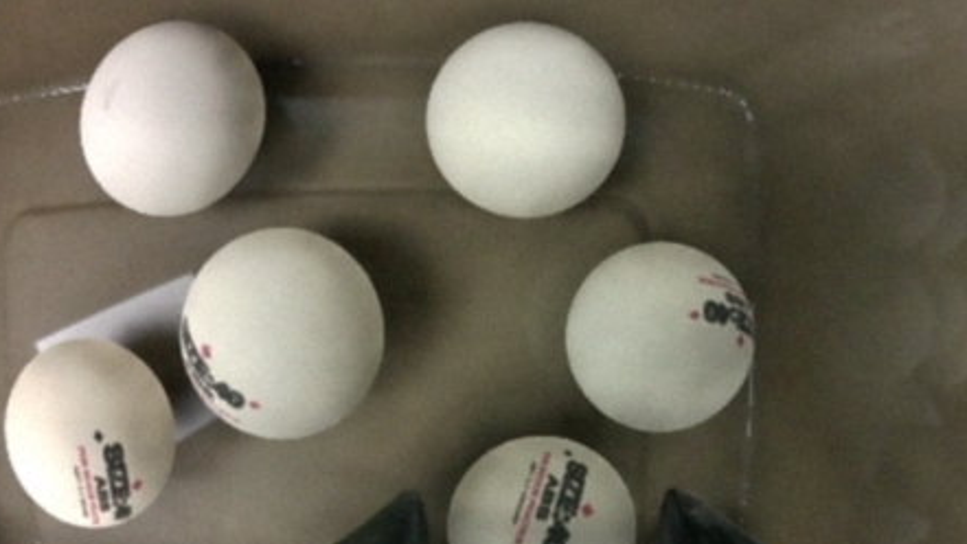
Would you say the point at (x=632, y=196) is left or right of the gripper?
Right

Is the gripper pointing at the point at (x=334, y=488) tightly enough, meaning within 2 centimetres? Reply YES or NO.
NO

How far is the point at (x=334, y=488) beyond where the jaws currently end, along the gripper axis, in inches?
0.4 inches

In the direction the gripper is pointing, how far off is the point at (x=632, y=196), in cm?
4.1 centimetres

